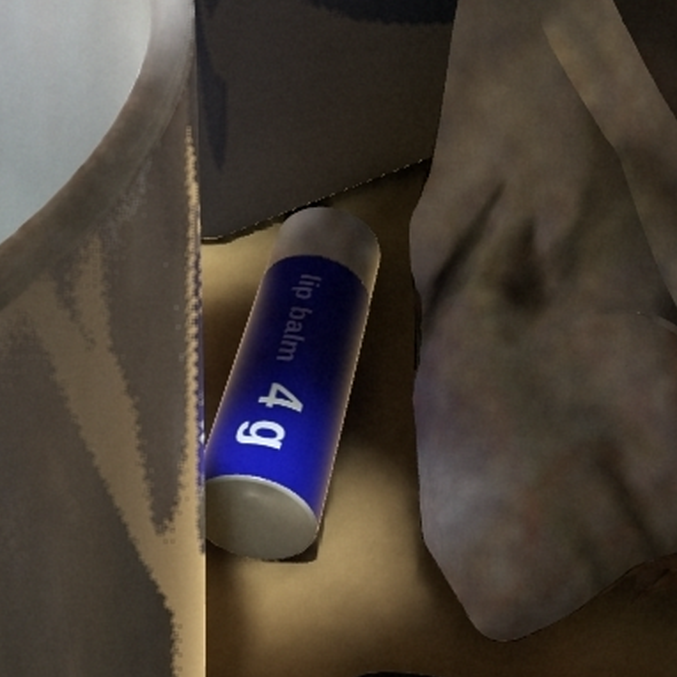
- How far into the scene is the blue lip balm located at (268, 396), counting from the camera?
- Approx. 7.7 inches
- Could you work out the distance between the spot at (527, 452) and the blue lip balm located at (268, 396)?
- Approx. 1.7 inches
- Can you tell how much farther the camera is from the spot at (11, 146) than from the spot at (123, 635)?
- Approx. 1.3 inches
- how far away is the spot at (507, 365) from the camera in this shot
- Approx. 7.2 inches
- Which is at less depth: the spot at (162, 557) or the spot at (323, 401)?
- The spot at (162, 557)
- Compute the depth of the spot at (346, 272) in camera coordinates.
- Approx. 8.7 inches
